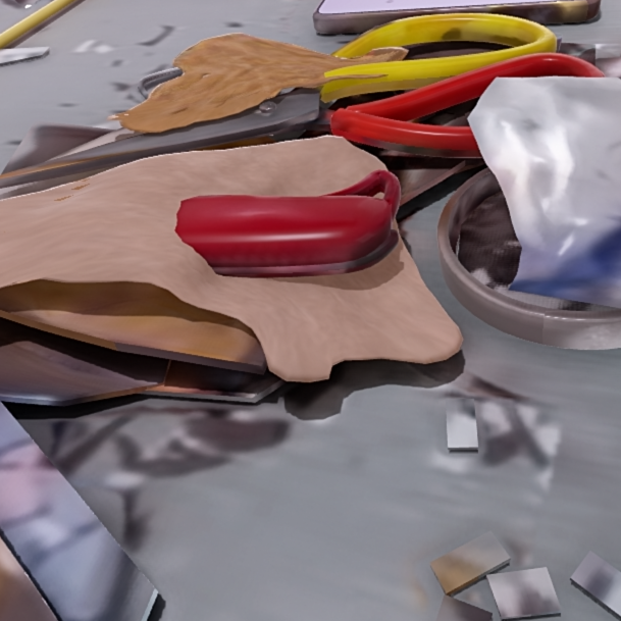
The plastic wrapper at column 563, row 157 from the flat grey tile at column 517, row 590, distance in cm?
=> 11.2 cm
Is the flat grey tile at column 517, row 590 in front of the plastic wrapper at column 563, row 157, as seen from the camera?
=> yes
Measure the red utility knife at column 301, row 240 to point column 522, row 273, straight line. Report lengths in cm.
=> 6.2 cm
